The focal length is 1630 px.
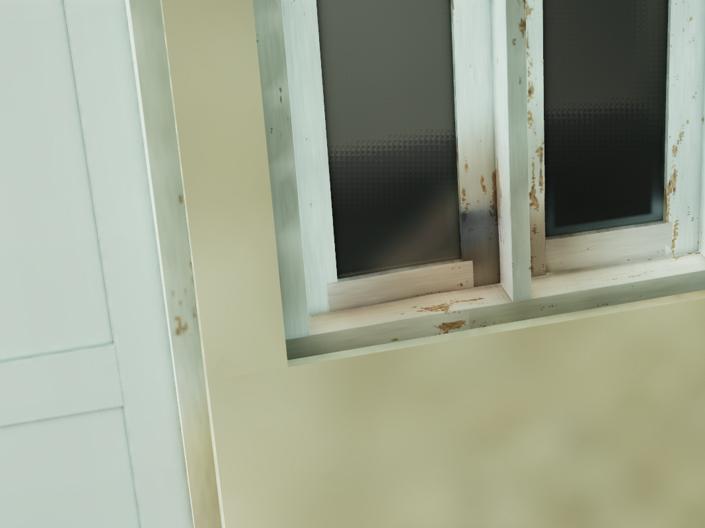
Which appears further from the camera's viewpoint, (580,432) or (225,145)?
(580,432)

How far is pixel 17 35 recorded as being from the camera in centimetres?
295.9

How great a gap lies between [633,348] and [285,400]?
73.8cm

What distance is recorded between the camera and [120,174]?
3102 mm

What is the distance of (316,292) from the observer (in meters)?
3.32

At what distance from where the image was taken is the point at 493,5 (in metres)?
3.14

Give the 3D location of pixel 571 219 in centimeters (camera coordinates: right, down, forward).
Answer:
(45.7, -9.3, 341.1)

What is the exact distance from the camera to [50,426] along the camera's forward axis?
329.6 cm

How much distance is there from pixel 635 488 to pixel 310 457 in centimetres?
73.9

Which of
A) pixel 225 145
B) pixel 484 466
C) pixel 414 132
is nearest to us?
pixel 225 145

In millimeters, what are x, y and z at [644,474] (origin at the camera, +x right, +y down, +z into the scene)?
(633, 456, 3550)

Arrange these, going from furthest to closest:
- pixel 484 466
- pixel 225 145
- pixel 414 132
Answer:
pixel 484 466 > pixel 414 132 > pixel 225 145

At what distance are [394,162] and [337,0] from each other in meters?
0.36

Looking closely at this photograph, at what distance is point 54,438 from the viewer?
3.31 meters

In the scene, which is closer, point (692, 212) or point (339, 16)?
point (339, 16)

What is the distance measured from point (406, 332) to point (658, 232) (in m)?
0.59

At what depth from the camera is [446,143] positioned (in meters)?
3.27

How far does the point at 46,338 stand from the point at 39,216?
26.1 centimetres

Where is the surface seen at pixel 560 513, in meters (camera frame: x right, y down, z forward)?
(0.451, 0.542, 3.544)

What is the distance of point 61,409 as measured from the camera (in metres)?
3.28

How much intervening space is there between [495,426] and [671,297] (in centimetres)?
45.4

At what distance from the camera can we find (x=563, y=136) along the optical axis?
332.4 centimetres
